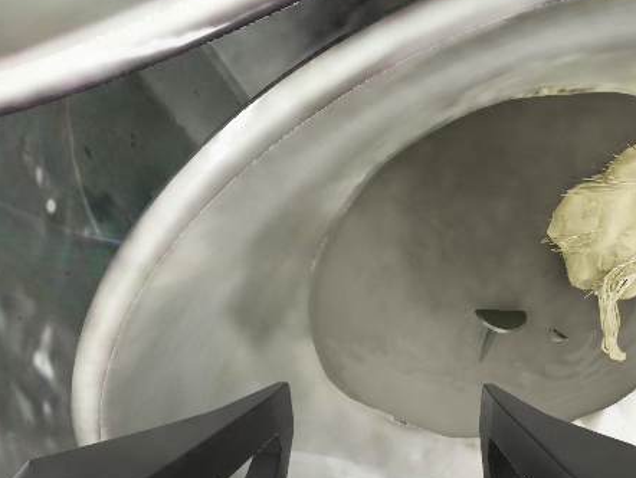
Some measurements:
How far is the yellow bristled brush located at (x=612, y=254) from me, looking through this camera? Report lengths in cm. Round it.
The camera is 18 cm from the yellow bristled brush located at (x=612, y=254).
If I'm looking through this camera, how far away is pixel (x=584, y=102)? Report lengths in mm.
Maybe 161 mm.
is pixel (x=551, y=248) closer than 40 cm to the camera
yes
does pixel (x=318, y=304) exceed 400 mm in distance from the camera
no
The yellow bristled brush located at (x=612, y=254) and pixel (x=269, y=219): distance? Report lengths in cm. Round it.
I'd say 13 cm.
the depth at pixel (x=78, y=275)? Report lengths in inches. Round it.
About 15 in from the camera.
